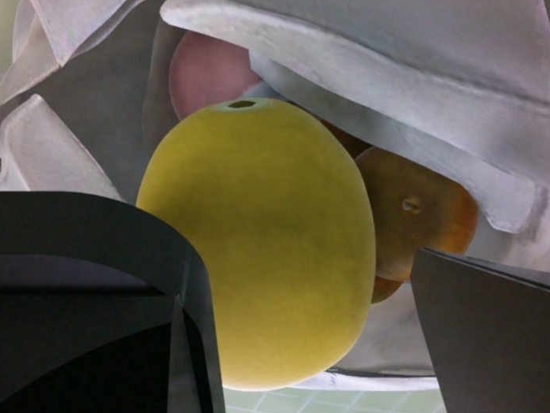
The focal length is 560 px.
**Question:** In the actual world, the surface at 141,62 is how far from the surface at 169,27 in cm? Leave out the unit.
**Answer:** 5.5

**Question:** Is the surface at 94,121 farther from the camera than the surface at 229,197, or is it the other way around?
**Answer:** surface at 94,121

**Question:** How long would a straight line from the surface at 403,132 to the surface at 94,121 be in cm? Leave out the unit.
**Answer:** 13.3

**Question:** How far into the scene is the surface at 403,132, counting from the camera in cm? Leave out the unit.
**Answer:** 14.1

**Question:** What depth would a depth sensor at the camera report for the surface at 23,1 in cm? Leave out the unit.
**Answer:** 16.6

